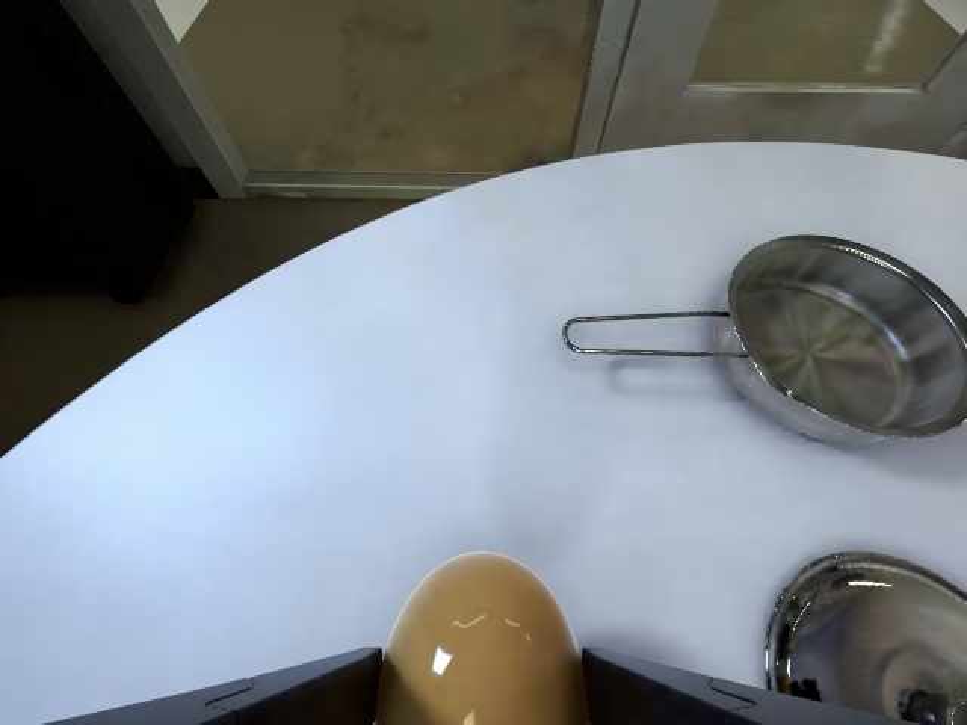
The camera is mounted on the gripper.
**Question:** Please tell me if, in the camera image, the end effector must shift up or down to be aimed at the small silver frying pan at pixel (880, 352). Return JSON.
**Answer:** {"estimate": "up"}

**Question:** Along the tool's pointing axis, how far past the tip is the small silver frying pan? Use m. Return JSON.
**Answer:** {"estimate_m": 0.09}

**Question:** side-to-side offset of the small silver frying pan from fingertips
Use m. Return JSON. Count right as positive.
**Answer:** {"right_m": 0.19}

